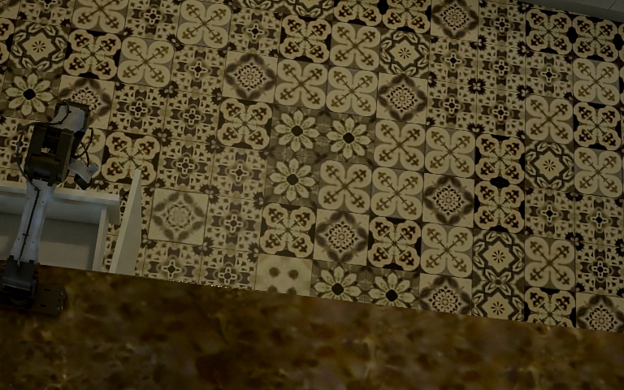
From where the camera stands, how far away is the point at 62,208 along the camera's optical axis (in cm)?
275.9

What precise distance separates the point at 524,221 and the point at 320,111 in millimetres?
884

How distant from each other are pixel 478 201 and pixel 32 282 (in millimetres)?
1996

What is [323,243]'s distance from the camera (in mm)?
3786

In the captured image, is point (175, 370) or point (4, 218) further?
point (4, 218)

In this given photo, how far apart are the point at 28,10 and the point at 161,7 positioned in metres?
0.499

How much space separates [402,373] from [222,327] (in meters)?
0.474

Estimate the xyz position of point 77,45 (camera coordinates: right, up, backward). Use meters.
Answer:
(-0.887, 0.567, -3.910)

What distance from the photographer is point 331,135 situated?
12.932 feet

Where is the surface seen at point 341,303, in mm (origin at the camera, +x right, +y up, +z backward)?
(77, -281, -2677)

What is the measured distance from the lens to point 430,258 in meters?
3.829

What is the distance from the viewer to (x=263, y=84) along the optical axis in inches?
156.42

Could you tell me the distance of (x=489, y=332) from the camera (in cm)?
271.1

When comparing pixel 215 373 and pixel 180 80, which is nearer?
pixel 215 373

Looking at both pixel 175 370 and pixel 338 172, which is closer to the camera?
pixel 175 370

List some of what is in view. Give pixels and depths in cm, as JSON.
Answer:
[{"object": "cabinet door", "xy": [124, 242], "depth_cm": 294.2}]

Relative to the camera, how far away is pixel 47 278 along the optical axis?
258.2 centimetres

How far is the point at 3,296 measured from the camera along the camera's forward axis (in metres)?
2.520
